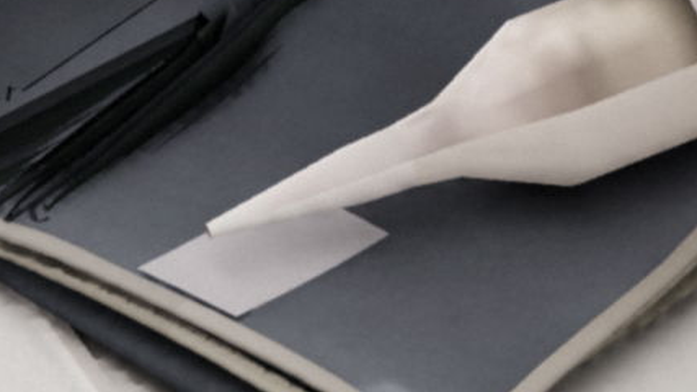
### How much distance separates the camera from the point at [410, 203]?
The camera is 72 centimeters from the point at [410, 203].

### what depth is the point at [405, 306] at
The depth is 69 centimeters.

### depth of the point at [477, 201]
I'd say 72 centimeters.

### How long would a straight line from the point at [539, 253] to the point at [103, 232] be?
My estimate is 11 centimeters.

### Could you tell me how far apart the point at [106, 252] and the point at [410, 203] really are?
8 centimeters or so.

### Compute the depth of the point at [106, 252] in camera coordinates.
Somewhere near 71 centimeters.

